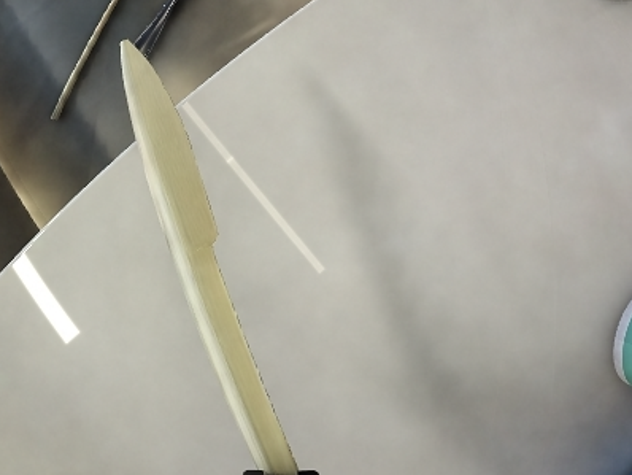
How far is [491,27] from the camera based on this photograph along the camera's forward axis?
19.5cm

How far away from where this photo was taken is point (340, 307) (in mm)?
193

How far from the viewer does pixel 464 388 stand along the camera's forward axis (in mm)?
199

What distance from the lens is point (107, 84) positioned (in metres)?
0.346

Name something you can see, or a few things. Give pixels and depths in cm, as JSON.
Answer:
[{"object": "pale utensil", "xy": [184, 224], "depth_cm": 10.9}]

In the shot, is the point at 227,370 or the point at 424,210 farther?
the point at 424,210

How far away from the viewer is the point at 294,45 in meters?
0.188

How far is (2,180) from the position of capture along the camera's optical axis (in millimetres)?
331

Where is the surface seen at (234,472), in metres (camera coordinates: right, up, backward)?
(-0.039, -0.120, -0.192)

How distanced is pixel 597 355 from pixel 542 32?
0.185m

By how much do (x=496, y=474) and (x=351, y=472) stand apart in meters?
0.085

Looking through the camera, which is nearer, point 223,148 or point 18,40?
point 223,148

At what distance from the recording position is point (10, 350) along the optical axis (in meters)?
0.181

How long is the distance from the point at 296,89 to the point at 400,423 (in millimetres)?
169

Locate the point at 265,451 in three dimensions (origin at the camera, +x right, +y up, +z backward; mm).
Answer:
(-13, -63, -114)

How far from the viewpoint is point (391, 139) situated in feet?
0.631

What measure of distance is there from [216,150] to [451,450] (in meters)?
0.193
